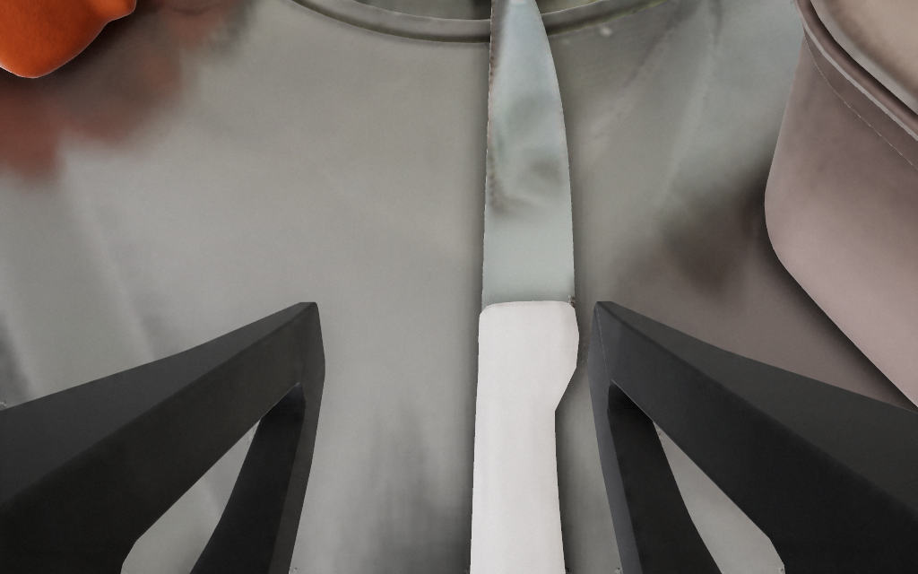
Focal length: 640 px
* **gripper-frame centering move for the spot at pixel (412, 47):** 13 mm left, 27 mm up
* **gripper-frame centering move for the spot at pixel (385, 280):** 19 mm left, 22 mm down
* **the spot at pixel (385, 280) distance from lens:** 168 mm
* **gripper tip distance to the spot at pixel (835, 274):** 90 mm
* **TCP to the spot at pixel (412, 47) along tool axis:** 113 mm
